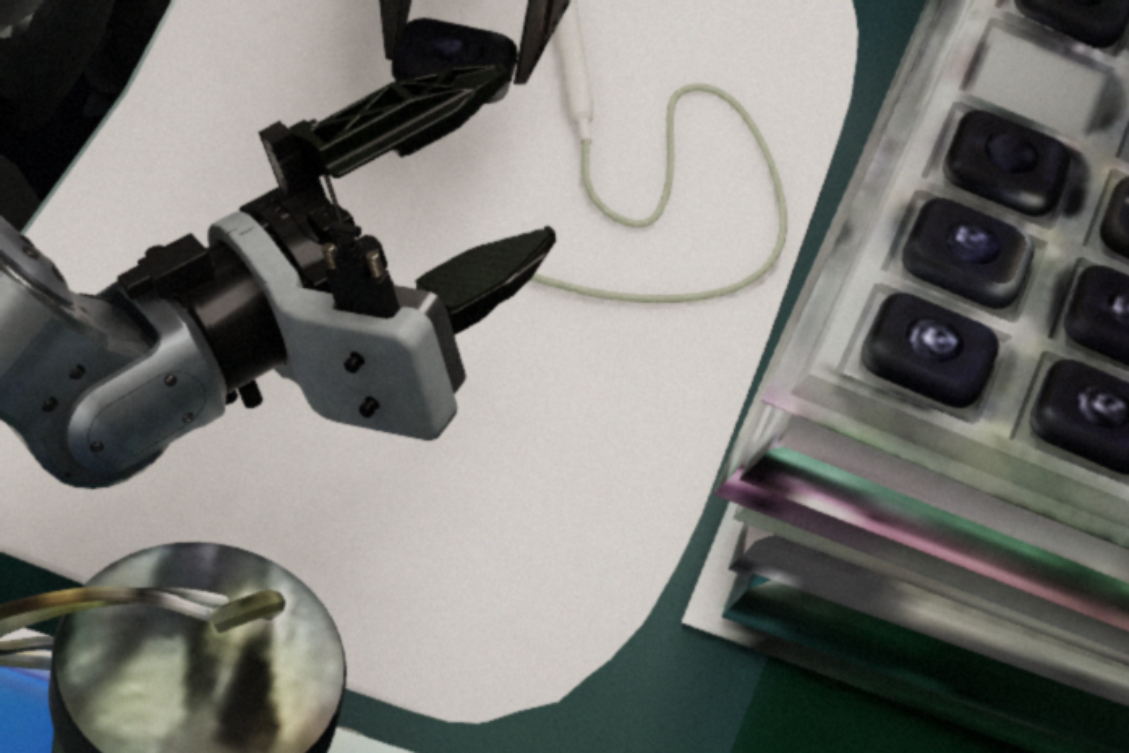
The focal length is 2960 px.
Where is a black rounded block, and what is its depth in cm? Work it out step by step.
Location: (1022, 172)
Edges: (951, 140), (1062, 185)
Apparent span = √((1062 − 951)² + (185 − 140)²) = 120 px
True span ≈ 4.9 cm
Depth = focal length × true span ÷ apparent span = 2960 × 4.9 ÷ 120 = 120.9 cm
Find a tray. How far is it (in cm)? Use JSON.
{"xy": [1005, 551], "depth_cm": 113.4}
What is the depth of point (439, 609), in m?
1.170
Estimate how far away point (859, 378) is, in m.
1.137
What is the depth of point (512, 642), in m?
1.168
